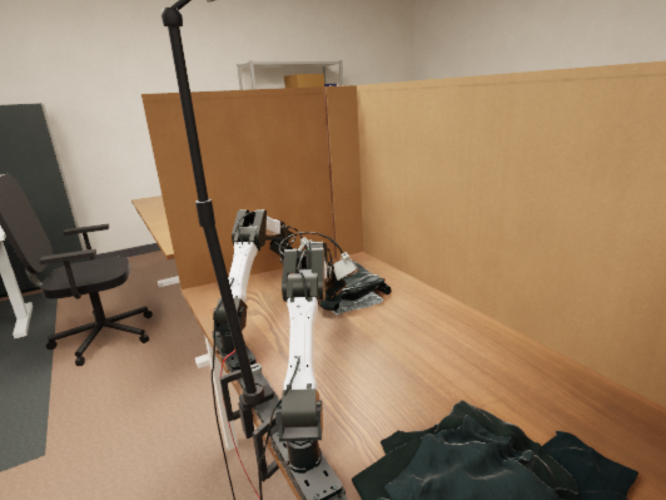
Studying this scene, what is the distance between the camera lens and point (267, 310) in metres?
1.555

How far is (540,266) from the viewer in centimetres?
118.0

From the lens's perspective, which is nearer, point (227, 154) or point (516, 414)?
point (516, 414)

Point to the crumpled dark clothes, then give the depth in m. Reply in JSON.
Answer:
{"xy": [580, 463], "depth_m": 0.815}

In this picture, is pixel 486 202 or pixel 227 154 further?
pixel 227 154

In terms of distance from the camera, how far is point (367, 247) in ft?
6.637

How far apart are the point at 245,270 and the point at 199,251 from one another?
0.524 meters

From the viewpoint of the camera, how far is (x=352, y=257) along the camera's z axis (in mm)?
1998

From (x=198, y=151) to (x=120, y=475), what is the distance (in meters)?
1.644

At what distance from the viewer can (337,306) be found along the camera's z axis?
1469 millimetres

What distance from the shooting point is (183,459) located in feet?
6.203

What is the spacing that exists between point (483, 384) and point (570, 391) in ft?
0.677

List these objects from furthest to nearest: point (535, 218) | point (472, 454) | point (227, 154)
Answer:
1. point (227, 154)
2. point (535, 218)
3. point (472, 454)

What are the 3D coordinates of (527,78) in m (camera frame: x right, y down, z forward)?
(0.508, -0.447, 1.094)

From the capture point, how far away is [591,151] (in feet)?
3.231

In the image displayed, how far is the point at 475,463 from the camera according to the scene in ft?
2.679

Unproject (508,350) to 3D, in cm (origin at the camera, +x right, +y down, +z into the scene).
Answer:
(51.1, 29.1, 121.3)

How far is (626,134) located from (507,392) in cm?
65.9
